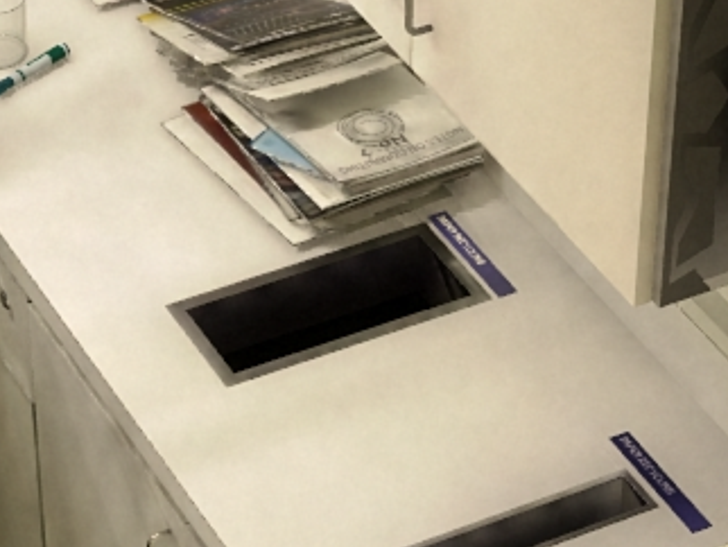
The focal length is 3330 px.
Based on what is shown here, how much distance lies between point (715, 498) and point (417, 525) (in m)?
0.329

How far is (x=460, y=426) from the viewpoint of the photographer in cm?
373.5

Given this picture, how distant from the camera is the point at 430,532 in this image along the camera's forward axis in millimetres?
3598

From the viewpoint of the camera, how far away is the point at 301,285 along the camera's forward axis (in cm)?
396.2

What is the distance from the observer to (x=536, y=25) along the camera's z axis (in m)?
3.155

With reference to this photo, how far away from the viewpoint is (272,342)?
415.7cm

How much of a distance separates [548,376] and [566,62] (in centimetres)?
75.1

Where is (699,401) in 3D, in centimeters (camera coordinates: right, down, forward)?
(37.8, 14.4, 376.2)

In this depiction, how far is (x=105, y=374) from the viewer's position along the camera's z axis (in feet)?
12.478

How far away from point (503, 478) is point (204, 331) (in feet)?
1.498

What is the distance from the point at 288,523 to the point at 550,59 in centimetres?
70.7

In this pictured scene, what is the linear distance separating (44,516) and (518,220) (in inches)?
28.23

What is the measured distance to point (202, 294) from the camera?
3.915 meters

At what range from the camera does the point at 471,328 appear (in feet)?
12.695

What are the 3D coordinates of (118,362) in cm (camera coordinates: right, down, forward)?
(-28.1, 10.2, 381.9)

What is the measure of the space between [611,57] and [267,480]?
82.6 centimetres

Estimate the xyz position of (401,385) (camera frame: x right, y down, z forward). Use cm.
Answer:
(4.2, 12.7, 379.0)

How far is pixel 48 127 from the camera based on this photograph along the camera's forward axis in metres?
4.178
